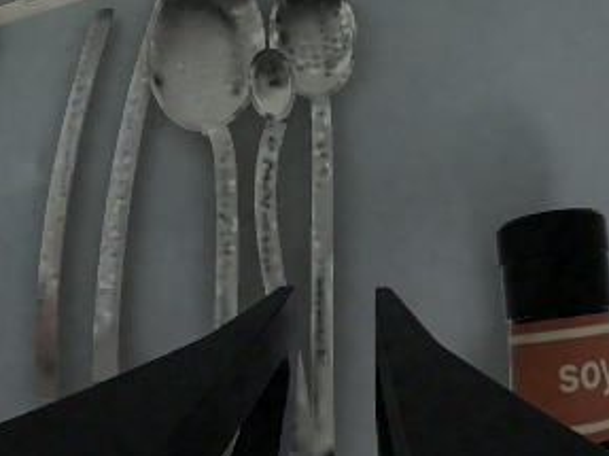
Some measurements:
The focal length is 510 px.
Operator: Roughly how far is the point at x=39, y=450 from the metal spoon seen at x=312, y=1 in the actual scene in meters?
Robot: It comes to 0.171 m.
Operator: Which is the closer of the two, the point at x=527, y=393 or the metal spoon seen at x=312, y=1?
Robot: Pretty sure it's the point at x=527, y=393.
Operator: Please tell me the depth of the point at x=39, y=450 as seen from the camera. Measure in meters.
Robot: Depth: 0.037 m.
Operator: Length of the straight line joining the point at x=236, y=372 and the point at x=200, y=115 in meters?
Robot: It's about 0.125 m.
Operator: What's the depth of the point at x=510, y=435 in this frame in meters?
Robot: About 0.040 m from the camera.
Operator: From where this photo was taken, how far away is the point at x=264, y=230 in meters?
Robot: The camera is 0.152 m from the point at x=264, y=230.
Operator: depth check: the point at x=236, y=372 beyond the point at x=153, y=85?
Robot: No
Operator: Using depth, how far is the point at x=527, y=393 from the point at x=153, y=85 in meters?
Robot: roughly 0.147 m
